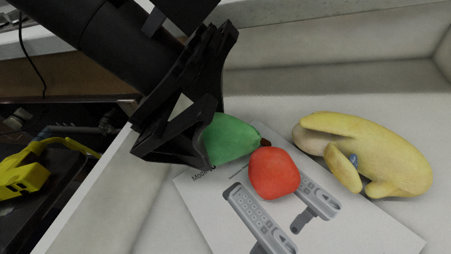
Query: Grasp planning: width of the red toy near (271, 173)?
Result: I'd put it at 49 mm.
Query: Which one is farther, camera-wise: the yellow power splitter or the pale yellow toy near (338, 139)?
Result: The yellow power splitter.
Query: What's the depth to the red toy near (271, 173)?
Result: Roughly 185 mm.
Query: Verify: width of the pale yellow toy near (338, 139) > 100 mm?
Result: No
